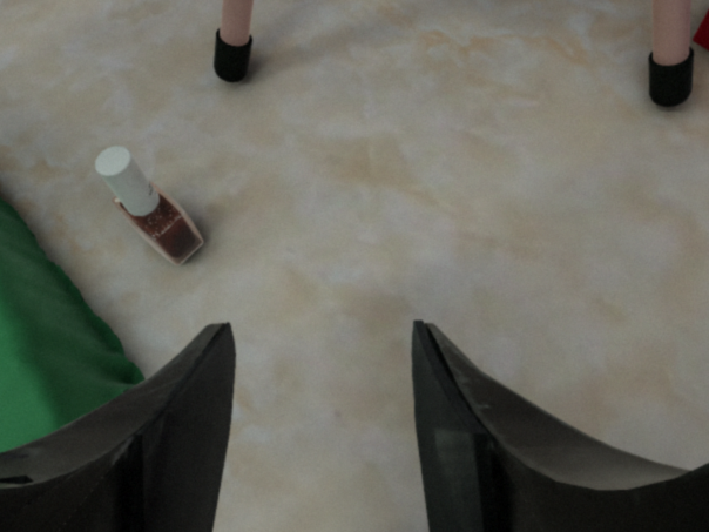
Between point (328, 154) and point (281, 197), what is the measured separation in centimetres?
3.5

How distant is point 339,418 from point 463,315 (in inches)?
2.82

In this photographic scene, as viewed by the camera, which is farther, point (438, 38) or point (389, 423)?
point (438, 38)

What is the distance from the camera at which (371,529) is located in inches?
9.54

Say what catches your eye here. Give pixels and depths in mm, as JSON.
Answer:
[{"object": "white nail polish cap", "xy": [133, 187], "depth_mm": 260}, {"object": "small bottle", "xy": [160, 224], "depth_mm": 276}, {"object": "pink music stand", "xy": [673, 20], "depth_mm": 273}]

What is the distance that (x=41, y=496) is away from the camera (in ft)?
0.20

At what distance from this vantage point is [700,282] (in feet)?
0.90

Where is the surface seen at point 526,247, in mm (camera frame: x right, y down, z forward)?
(81, -9, 289)

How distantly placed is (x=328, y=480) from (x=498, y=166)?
0.17m

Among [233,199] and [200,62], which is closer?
[233,199]

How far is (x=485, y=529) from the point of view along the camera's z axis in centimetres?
8.4

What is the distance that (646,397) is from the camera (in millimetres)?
254

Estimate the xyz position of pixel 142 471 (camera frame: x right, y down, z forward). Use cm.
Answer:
(-2.9, 2.8, 8.4)

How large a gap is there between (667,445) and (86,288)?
270 mm

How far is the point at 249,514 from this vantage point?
24.9 centimetres

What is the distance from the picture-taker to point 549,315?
0.27 metres

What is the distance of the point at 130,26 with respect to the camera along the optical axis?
37.8 centimetres

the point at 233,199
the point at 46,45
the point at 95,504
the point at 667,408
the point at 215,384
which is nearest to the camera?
the point at 95,504
